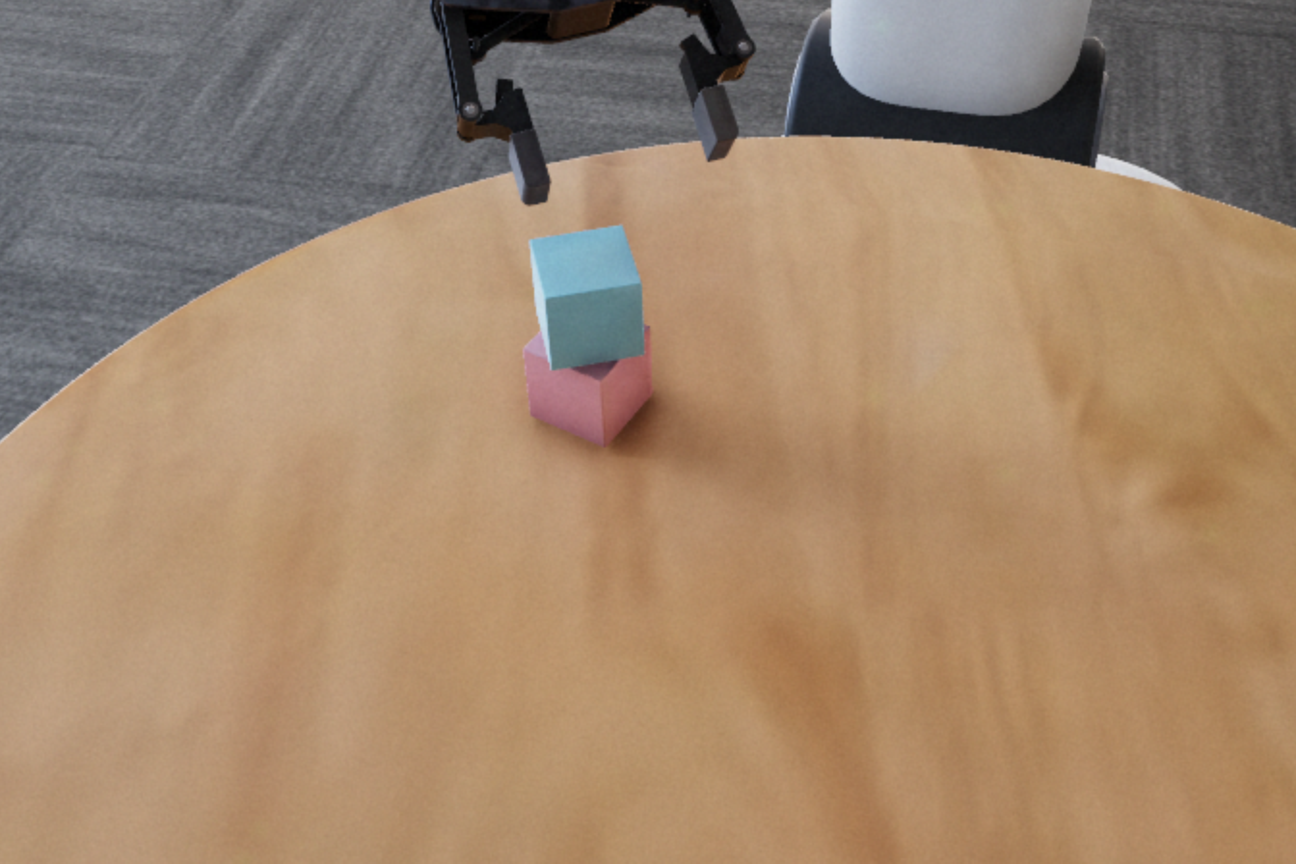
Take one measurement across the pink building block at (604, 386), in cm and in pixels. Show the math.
Real size ≈ 4.2 cm
Opposite edges: (526, 391), (651, 384)
Size in the image = √((651 - 526)² + (391 - 384)²) = 125 px
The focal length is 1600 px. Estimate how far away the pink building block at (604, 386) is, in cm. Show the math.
Depth = focal length × real size / size in the image = 1600 × 4.2 / 125 = 53.8 cm
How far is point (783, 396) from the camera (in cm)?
53.0
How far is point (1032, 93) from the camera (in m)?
0.917
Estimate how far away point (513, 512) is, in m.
0.498
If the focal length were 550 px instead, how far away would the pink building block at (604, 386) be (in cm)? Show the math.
Depth = focal length × real size / size in the image = 550 × 4.2 / 125 = 18.5 cm
